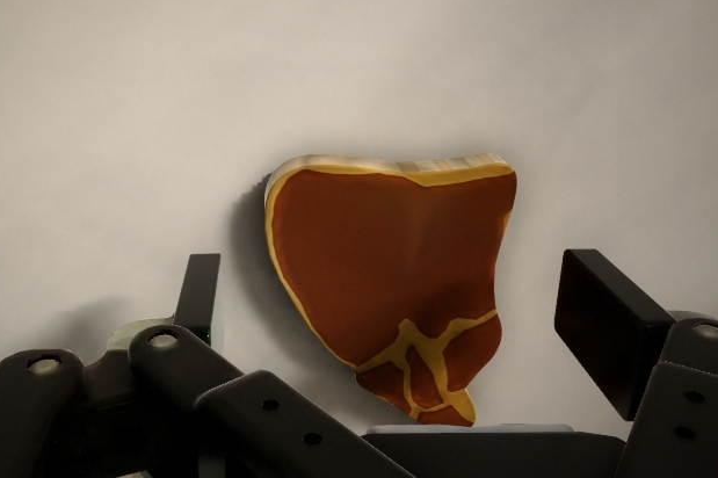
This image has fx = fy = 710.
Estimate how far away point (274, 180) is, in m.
0.180
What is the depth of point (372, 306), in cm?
19.0
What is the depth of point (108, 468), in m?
0.116
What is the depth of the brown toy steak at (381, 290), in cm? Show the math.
Physical size ≈ 5.6 cm
Edges: (285, 290), (493, 290)
Size in the image = 493 − 285 = 208 px
Distance = focal length × physical size ÷ size in the image = 710 × 5.6 ÷ 208 = 19.1 cm
